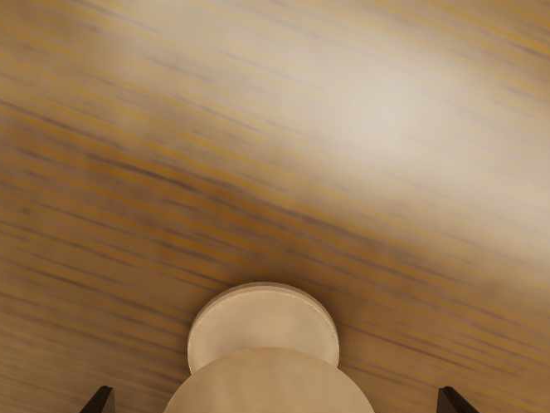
**Question:** How do I get my jaws over to pixel (247, 291)? Need all three directions.
**Answer:** Left by 0.006 metres; up by 0.021 metres; forward by 0.021 metres.

**Question:** How do I get my jaws over to pixel (474, 322)? Need all three directions.
**Answer:** Right by 0.056 metres; up by 0.010 metres; forward by 0.027 metres.

**Question:** How do I get my jaws over to pixel (154, 272)? Need all three directions.
**Answer:** Left by 0.031 metres; up by 0.025 metres; forward by 0.025 metres.

